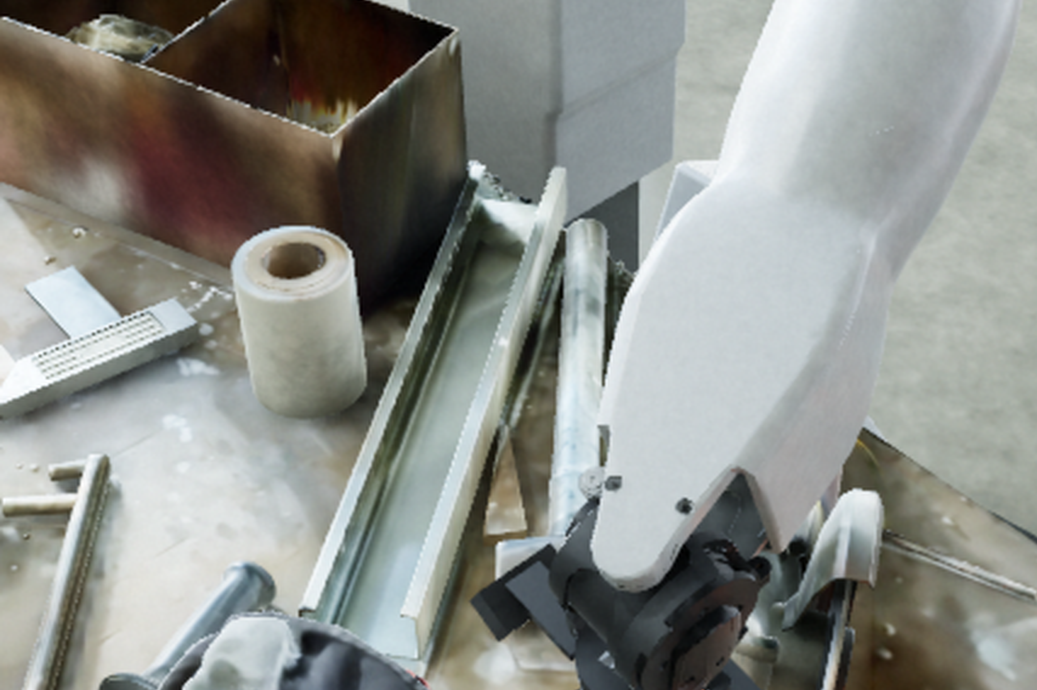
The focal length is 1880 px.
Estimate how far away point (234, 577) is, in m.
1.13
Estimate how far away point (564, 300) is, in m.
1.33
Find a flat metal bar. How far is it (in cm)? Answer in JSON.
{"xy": [32, 389], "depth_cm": 124.5}
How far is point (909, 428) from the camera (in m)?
2.62
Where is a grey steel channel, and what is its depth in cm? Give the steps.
Pixel: (367, 545)
Opposite edges: (389, 384), (499, 419)
Apparent size = sqrt((499 - 389)^2 + (419 - 384)^2) = 115 px
True size: about 7.6 cm
Distance from the camera = focal length * true size / apparent size = 1880 * 7.6 / 115 = 124.2 cm
